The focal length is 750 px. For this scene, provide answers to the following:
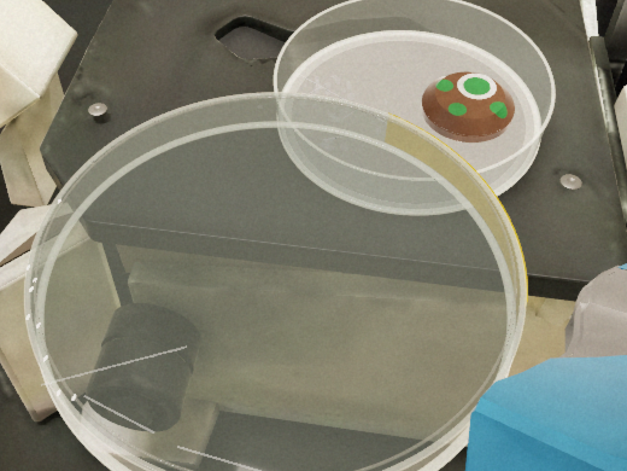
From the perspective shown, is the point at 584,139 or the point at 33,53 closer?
the point at 584,139

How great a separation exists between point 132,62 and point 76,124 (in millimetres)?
40

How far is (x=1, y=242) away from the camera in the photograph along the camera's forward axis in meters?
0.314

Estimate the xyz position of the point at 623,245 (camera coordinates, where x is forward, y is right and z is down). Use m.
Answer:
(0.232, 0.094, 0.003)

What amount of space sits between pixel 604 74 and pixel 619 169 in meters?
0.087

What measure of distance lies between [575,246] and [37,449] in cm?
27.3

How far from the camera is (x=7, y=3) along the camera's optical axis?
0.944 feet

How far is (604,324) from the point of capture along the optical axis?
100 mm

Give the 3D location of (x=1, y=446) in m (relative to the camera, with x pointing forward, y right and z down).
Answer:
(0.367, -0.153, 0.103)

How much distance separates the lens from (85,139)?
10.34 inches

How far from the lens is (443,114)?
24.9 centimetres

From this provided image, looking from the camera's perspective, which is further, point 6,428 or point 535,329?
point 6,428

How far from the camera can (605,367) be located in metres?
0.082

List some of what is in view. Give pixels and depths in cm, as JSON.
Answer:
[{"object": "brown spotted dome", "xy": [455, 117], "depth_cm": 24.7}, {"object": "clear petri dish lid", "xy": [236, 374], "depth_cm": 13.0}]

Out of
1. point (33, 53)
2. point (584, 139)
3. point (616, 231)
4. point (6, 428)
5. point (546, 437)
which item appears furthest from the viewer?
point (6, 428)

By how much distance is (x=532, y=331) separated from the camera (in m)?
0.295

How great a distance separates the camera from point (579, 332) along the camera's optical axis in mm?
97

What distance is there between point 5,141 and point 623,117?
0.820 ft
